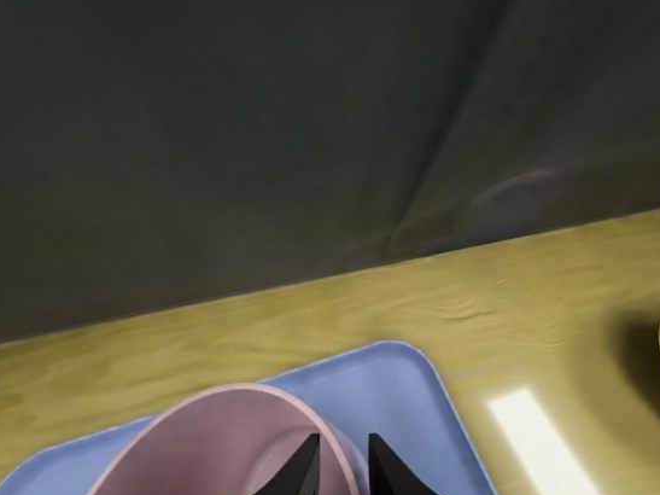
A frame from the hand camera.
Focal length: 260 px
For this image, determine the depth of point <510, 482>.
Roughly 14.1 centimeters from the viewpoint.

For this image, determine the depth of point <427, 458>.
Roughly 15.3 centimeters from the viewpoint.

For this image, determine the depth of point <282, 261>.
Roughly 21.5 centimeters from the viewpoint.

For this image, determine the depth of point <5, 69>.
Roughly 8.5 centimeters from the viewpoint.

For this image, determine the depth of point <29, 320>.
Roughly 23.8 centimeters from the viewpoint.

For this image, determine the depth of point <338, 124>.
Roughly 11.2 centimeters from the viewpoint.

